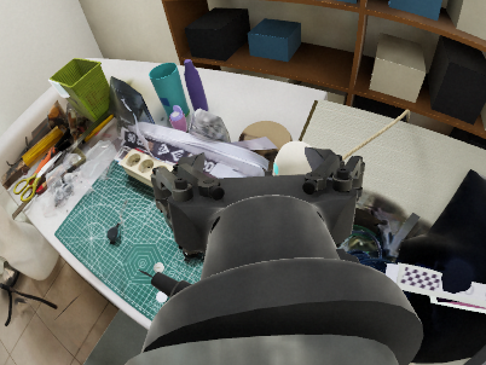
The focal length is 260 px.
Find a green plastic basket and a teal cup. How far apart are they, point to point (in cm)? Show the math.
Green plastic basket: at (86, 77), depth: about 67.7 cm
Teal cup: at (167, 86), depth: about 63.6 cm
Offset across the image: about 27.5 cm
Depth offset = 67.7 - 63.6 = 4.1 cm
Total distance = sqrt(offset across the image^2 + depth offset^2) = sqrt(27.5^2 + 4.1^2) = 27.8 cm
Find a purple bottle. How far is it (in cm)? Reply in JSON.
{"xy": [191, 86], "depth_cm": 65.2}
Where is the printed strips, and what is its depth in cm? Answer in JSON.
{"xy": [172, 158], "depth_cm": 59.7}
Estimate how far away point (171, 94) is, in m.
0.660
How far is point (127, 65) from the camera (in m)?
1.024
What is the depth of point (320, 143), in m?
0.574
